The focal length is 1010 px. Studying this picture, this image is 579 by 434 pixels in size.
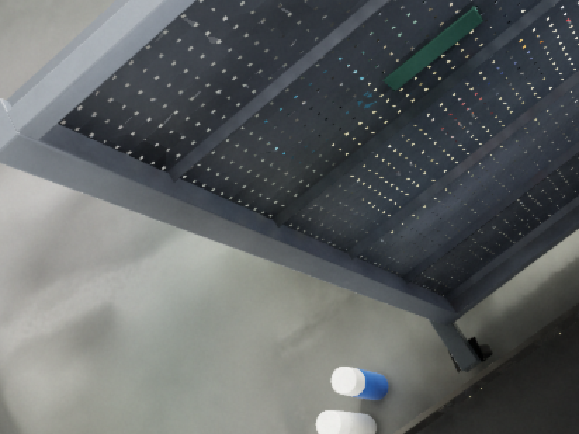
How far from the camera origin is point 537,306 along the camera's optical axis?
2.312 metres

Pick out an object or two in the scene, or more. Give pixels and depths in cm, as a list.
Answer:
- white cylindrical container (340, 420): 224.1 cm

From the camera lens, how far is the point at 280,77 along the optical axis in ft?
3.907

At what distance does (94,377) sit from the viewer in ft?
9.225

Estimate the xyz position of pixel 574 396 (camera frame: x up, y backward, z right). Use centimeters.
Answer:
(-39.9, -223.2, 63.1)

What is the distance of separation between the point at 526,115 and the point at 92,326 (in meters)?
1.599

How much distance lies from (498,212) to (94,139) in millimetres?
1037

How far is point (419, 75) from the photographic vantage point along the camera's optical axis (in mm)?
1368

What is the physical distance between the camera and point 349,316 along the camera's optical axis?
2.514 m

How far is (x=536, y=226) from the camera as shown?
7.186 ft

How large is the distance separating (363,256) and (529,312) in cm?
68.3

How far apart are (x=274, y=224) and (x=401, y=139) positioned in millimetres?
226

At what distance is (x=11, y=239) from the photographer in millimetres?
3056

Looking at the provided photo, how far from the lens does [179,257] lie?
2.776m

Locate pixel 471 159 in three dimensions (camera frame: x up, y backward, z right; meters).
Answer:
(0.096, -1.678, 0.303)
